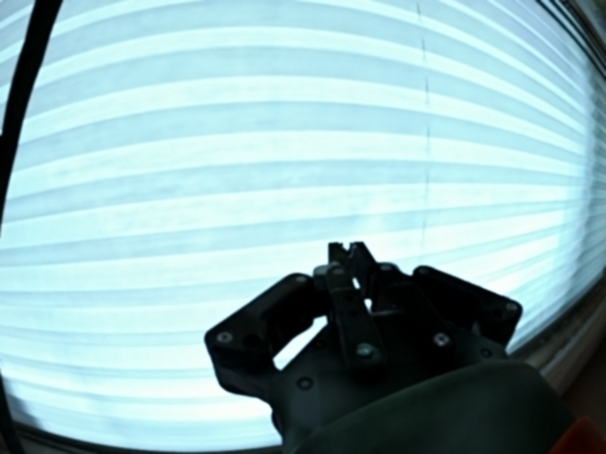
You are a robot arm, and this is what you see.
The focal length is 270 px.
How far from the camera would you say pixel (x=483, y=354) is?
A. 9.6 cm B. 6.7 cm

B

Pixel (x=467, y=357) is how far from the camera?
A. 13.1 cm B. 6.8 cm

B

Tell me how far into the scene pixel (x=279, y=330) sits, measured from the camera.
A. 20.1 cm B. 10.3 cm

B

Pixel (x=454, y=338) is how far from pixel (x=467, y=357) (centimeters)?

1.0 cm.

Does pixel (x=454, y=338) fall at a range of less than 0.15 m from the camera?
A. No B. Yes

B

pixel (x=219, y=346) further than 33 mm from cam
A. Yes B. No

A

